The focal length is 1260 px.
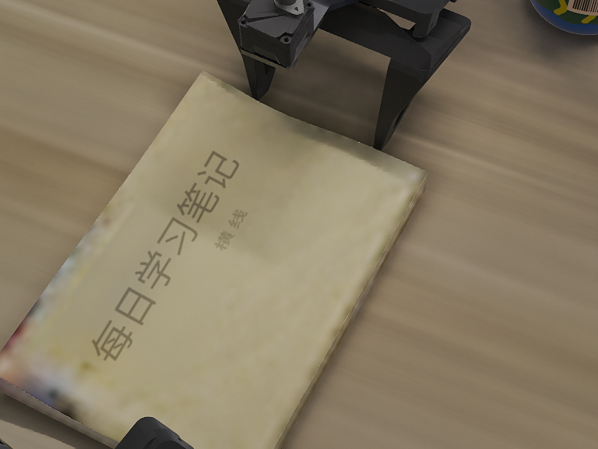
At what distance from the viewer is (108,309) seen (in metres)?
0.620

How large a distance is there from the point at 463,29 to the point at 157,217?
183mm

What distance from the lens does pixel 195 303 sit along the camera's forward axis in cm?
62.5

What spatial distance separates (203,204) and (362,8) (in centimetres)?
13.1

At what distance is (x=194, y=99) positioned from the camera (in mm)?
665

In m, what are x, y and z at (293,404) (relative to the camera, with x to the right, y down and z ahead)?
(-0.002, 0.086, 0.601)

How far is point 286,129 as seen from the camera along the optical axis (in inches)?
26.27

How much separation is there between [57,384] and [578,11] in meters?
0.342

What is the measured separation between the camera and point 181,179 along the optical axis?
65.1 centimetres

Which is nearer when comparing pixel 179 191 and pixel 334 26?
pixel 334 26

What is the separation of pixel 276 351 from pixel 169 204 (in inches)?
3.81

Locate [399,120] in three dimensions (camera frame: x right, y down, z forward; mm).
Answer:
(53, -55, 666)

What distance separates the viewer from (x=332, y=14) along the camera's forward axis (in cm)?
60.7

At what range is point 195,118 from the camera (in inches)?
26.05

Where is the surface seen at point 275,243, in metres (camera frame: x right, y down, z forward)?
(-0.012, 0.010, 0.637)

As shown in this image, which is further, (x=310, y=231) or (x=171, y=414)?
(x=310, y=231)

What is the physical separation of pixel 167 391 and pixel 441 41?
0.701ft

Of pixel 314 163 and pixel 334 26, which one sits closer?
pixel 334 26

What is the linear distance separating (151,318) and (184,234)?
4.8 centimetres

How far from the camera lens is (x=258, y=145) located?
0.663 m

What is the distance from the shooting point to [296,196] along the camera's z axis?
2.128 feet
